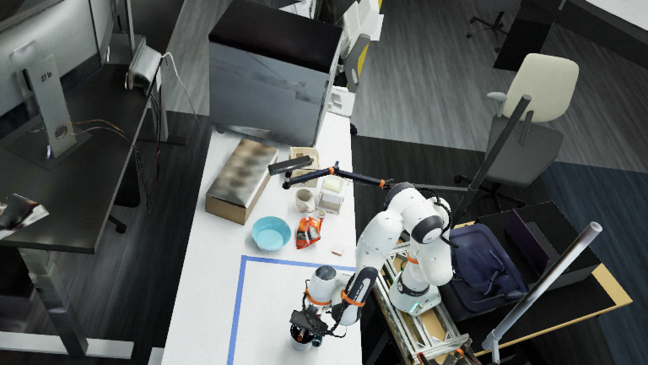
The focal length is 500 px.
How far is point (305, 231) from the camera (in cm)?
224.3
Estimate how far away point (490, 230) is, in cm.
219.3
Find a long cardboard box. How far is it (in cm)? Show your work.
Location: (250, 169)
Opposite edges: (220, 217), (261, 143)
Size in pixels = √((261 - 220)² + (217 - 143)²) = 85 px
Actual size ≈ 42.3 cm
Depth = focal length · actual size / size in pixels = 500 · 42.3 / 85 = 248.8 cm
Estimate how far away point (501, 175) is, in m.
3.114
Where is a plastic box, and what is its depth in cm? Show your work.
Location: (326, 203)
Opposite edges: (320, 191), (344, 197)
Size in pixels = √((344 - 320)² + (197 - 191)²) = 25 px
Actual size ≈ 12.2 cm
Depth = focal length · actual size / size in pixels = 500 · 12.2 / 25 = 244.0 cm
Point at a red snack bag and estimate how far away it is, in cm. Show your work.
Location: (305, 236)
Opposite edges: (307, 246), (311, 217)
Size in pixels = √((311 - 307)² + (246 - 217)²) = 29 px
Actual size ≈ 13.7 cm
Depth = focal length · actual size / size in pixels = 500 · 13.7 / 29 = 236.2 cm
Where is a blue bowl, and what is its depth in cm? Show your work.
Location: (264, 234)
Opposite edges: (257, 219), (283, 245)
Size in pixels = √((283 - 257)² + (245 - 219)²) = 37 px
Actual size ≈ 16.6 cm
Depth = focal length · actual size / size in pixels = 500 · 16.6 / 37 = 224.3 cm
